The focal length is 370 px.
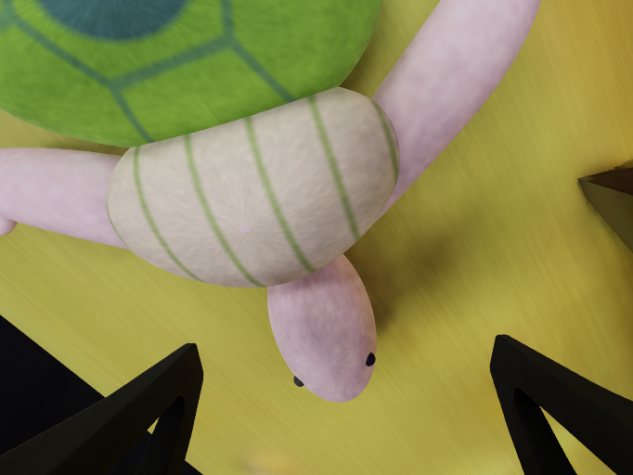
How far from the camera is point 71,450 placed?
6.4cm

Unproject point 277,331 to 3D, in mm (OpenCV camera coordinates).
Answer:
(-20, 49, 195)

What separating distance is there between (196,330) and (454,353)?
0.201 meters

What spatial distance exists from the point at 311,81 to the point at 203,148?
4.5 centimetres

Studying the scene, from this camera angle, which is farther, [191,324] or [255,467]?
[255,467]

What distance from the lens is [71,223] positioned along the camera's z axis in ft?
0.542

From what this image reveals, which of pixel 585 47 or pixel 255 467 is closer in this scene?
pixel 585 47

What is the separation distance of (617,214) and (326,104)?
0.201 metres

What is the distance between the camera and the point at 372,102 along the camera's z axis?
5.92 inches

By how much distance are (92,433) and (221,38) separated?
0.333ft

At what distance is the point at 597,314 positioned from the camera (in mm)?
284

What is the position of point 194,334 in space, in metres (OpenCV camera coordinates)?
(-0.091, 0.072, 0.280)

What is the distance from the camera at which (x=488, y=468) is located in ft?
1.161

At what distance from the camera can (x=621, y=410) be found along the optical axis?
6.7 centimetres

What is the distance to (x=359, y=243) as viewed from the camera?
0.832 ft

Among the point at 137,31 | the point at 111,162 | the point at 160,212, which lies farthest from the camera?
the point at 111,162

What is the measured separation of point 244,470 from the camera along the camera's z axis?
343 millimetres

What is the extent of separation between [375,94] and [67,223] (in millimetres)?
146

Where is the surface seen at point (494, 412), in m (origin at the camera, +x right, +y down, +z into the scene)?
(0.156, 0.153, 0.323)

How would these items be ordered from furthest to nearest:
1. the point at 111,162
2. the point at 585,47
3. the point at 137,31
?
the point at 585,47
the point at 111,162
the point at 137,31

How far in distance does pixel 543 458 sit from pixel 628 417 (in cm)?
3.3

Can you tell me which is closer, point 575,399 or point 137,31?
point 575,399

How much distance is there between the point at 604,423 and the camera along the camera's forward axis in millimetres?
67
